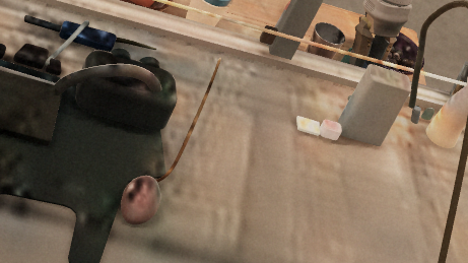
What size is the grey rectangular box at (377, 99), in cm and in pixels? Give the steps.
Real span: about 15.3 cm
Edges: (355, 140), (393, 71)
Span in the image = sqrt((393 - 355)^2 + (140 - 71)^2) = 79 px
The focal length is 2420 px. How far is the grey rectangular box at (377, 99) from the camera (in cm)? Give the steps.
Distance = focal length * real span / span in the image = 2420 * 15.3 / 79 = 468.7 cm
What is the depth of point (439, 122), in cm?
462.2
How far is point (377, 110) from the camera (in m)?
4.491
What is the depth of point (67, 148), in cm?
414.9
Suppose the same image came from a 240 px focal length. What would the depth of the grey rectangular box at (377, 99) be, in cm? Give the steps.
Distance = focal length * real span / span in the image = 240 * 15.3 / 79 = 46.5 cm
